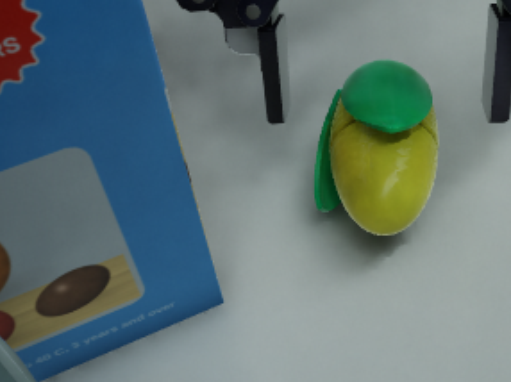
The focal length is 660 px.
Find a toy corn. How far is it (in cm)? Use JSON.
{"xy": [367, 129], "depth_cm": 22.5}
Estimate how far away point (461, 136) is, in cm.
27.0
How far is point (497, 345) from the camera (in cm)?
20.3
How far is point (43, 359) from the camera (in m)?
0.208
